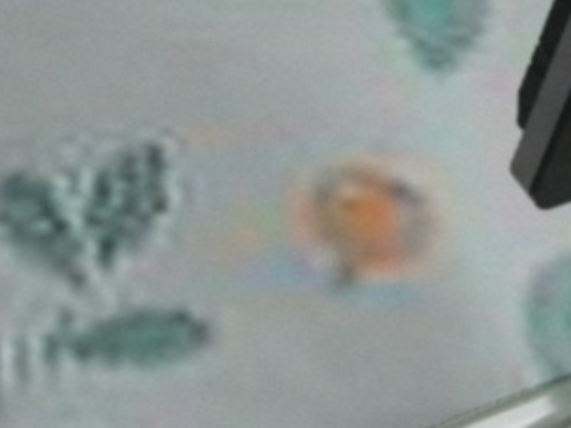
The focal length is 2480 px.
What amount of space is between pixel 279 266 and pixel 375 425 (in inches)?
1.28

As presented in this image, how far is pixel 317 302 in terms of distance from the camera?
1.279ft

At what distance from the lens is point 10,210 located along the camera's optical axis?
1.280ft

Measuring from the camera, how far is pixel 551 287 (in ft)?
1.32

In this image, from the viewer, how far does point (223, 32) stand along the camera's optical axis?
1.393ft

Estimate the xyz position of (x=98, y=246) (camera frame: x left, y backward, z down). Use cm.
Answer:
(2.9, -38.9, 0.5)

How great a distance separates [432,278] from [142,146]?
0.05 metres

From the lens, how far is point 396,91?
0.42 metres

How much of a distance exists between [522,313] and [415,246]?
21 mm

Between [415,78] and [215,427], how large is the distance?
85 mm

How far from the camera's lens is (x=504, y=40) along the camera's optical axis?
437 millimetres

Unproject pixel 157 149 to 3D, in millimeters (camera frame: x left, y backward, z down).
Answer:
(21, -404, -10)

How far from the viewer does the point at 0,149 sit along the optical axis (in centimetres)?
39.8

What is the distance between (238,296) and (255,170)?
0.03 metres

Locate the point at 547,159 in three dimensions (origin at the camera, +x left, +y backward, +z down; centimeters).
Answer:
(-3.7, -34.8, -0.8)

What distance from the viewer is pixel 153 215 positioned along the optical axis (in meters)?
0.40

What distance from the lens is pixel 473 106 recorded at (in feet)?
1.39
